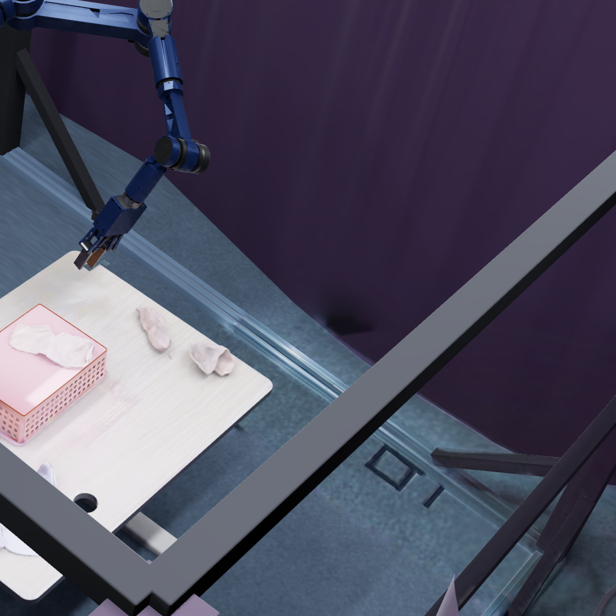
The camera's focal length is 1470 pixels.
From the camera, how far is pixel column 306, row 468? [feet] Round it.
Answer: 4 ft.
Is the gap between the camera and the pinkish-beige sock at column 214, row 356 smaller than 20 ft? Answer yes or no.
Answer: Yes.
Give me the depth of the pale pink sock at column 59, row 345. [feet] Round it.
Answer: 10 ft.
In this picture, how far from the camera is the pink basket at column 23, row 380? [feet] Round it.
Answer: 10 ft.
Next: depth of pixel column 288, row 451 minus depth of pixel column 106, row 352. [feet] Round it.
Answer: -6 ft.
